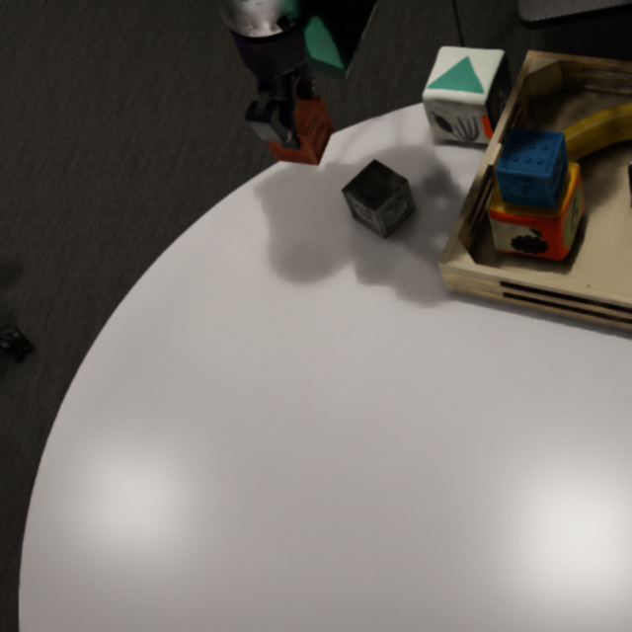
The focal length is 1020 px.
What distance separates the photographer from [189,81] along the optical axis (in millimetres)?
2493

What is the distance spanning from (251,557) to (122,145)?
162.1cm

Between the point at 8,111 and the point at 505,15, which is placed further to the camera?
the point at 8,111

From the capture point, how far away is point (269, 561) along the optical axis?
3.296ft

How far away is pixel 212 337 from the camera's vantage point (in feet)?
3.81

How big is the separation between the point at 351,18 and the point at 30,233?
5.279 ft

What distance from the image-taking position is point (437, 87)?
3.773 ft

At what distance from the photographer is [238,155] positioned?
2321 millimetres

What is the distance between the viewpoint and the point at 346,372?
1089mm

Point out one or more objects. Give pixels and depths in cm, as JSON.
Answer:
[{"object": "black white block", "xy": [479, 76], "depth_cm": 113.8}, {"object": "blue cube", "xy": [543, 162], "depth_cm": 98.5}, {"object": "grey block", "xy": [383, 187], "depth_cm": 113.4}]

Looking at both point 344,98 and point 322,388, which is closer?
point 322,388

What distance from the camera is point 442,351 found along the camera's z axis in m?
1.07

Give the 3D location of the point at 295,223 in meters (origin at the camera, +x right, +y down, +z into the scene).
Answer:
(-0.024, -0.109, 1.212)

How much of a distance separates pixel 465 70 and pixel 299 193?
0.24 m

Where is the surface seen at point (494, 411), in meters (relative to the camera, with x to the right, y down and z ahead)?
(0.177, 0.095, 1.019)

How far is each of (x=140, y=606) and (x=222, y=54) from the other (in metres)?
1.75

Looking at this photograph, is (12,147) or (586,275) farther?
(12,147)

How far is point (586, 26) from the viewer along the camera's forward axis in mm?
2222
